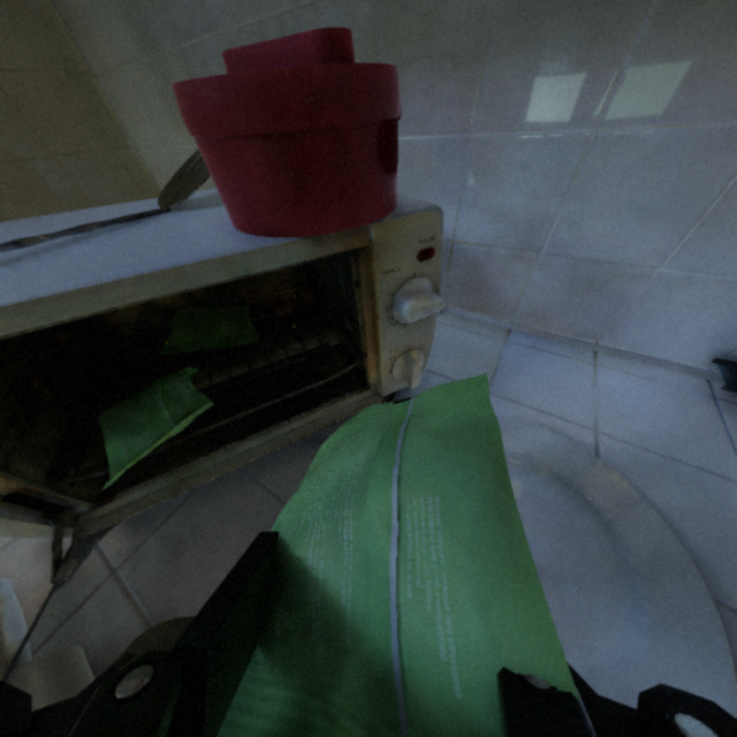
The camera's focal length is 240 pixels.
How far off is pixel column 641, row 583 from whoever took this picture? (in cm) Use a full sentence. -> Pixel column 641, row 583 sits 16.4 cm from the camera.
depth of the red container at column 299, row 169
(in cm) Use a full sentence. -> The distance between the lens and the red container at column 299, row 169 is 11.5 cm.
Check if the green packet at column 159, row 408 is closer to camera than pixel column 291, row 217. -> No
i need the depth for pixel column 599, row 317
(in cm) Use a full sentence. -> Pixel column 599, row 317 lies at roughly 31.2 cm from the camera.
